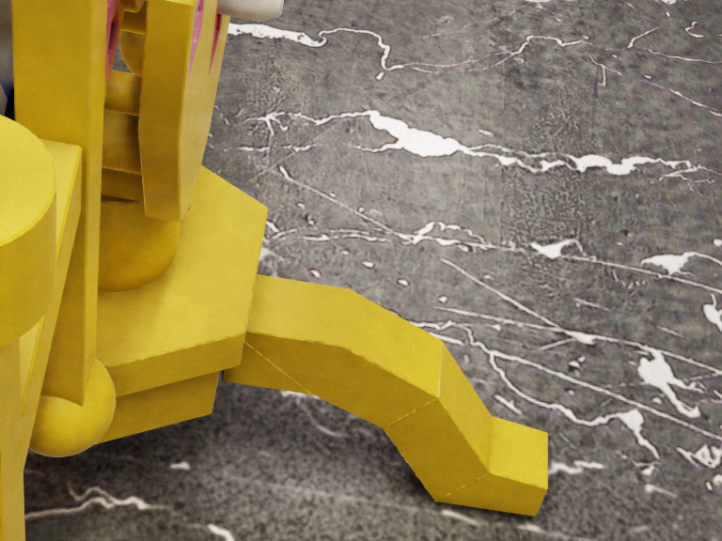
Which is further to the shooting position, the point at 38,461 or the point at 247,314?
the point at 38,461

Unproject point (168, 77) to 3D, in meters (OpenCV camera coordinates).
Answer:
(-0.026, -0.026, 0.193)

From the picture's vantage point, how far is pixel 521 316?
1.225 feet

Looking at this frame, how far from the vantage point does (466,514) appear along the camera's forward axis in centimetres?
32.9

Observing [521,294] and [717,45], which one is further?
[717,45]

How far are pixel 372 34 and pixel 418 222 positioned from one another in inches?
3.19

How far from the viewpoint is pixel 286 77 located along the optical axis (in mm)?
422

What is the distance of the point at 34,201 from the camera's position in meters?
0.134

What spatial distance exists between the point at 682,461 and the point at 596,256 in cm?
6.8

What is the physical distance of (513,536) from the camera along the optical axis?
327 mm

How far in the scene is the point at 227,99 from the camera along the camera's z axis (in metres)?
0.411

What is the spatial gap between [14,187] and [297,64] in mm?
298

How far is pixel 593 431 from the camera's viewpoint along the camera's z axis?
35.2 centimetres

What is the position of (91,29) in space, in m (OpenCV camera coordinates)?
(-0.033, -0.030, 0.175)

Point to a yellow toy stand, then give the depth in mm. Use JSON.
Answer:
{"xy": [352, 339], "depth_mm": 292}

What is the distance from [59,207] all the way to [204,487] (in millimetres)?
147

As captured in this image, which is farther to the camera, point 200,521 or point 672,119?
point 672,119

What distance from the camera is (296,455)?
33.2 centimetres
